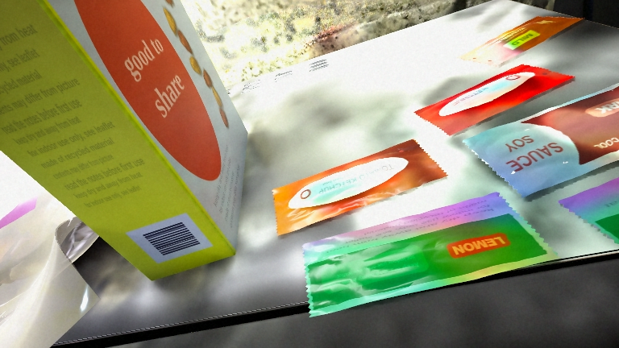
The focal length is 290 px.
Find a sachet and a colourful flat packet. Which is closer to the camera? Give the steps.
Sachet: at (486, 97), depth: about 17.5 cm
Colourful flat packet: at (396, 265), depth: about 11.3 cm
Comparison: 11.3 < 17.5
Closer to the camera: colourful flat packet
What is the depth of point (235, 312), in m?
0.12
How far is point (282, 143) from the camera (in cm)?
21.8
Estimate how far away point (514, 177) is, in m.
0.12
